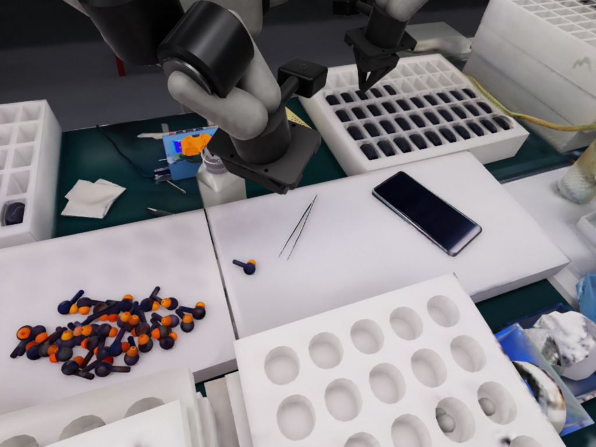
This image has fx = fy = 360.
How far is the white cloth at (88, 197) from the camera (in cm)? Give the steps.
Actual size ~ 8.5 cm
Edges: (65, 196), (115, 199)
Size in pixels = sqrt((115 - 65)**2 + (199 - 196)**2) = 50 px
Distance from the camera = focal length * actual size / size in pixels = 360 * 8.5 / 50 = 61.2 cm
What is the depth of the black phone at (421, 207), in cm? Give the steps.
Actual size ~ 16.2 cm
Edges: (386, 179), (469, 244)
Size in pixels = sqrt((469 - 386)**2 + (244 - 179)**2) = 105 px
Distance from the camera = focal length * actual size / size in pixels = 360 * 16.2 / 105 = 55.5 cm
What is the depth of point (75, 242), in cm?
48.8
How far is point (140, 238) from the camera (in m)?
0.499
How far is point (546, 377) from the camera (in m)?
0.350
